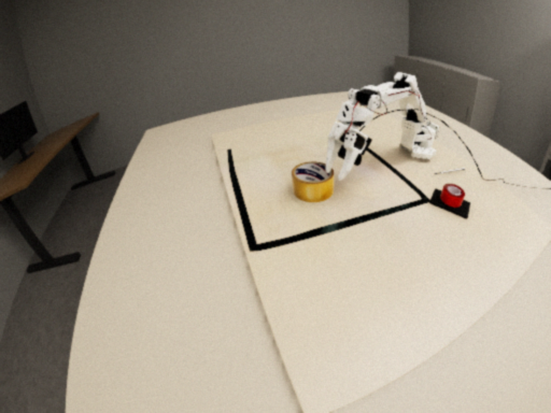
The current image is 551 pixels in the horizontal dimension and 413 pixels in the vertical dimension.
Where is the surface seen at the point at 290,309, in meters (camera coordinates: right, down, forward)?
(0.021, 0.148, 0.344)

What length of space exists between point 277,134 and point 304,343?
676mm

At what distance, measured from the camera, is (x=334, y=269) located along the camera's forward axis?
39.0 cm

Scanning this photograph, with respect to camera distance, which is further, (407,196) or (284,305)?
(407,196)

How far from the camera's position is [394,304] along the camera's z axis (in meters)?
0.324

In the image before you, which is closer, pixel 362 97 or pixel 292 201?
pixel 362 97

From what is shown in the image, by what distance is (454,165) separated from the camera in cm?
60.0

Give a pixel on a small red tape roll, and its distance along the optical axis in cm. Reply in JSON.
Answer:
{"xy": [453, 190], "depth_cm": 47.0}

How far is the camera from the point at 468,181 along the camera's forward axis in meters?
0.535

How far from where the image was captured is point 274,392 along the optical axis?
0.260 m

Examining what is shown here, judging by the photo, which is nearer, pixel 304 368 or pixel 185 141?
pixel 304 368

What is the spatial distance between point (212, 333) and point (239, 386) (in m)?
0.091

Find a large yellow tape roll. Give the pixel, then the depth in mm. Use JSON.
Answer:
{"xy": [324, 183], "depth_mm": 501}

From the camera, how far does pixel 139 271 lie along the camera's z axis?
1.419ft

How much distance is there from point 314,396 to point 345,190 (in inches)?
16.49

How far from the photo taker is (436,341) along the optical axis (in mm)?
265

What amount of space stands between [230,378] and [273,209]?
335 millimetres

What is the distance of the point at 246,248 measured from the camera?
44.4 cm

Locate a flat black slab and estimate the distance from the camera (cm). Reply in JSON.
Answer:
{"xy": [463, 210], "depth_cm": 44.4}

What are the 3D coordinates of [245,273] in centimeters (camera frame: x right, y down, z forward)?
(-5.0, 11.4, 41.6)
